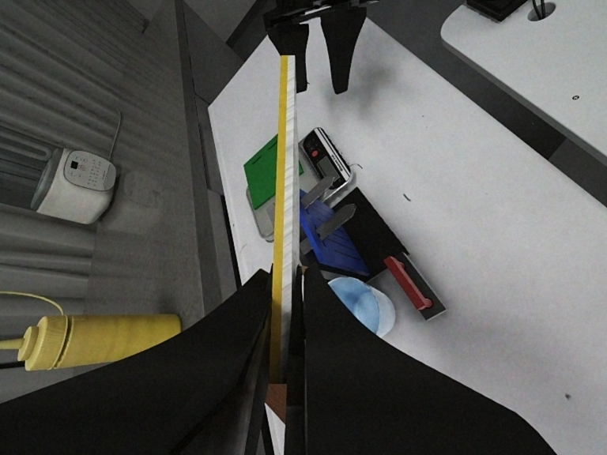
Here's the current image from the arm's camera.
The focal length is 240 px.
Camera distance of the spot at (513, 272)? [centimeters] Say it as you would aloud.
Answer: Twenty-four centimetres.
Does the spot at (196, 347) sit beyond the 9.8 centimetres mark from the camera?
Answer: No.
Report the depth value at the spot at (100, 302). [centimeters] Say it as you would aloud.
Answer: Sixty-five centimetres.
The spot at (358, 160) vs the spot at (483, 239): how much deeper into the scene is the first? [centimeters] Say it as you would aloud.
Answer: Thirteen centimetres.
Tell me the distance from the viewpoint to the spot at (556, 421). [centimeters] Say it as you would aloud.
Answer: Twenty centimetres.
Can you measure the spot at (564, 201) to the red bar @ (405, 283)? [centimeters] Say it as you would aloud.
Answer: Seventeen centimetres.
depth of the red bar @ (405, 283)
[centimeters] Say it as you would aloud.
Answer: Twenty-four centimetres.
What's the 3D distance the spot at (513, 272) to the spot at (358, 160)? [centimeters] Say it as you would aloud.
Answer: Twenty-five centimetres.
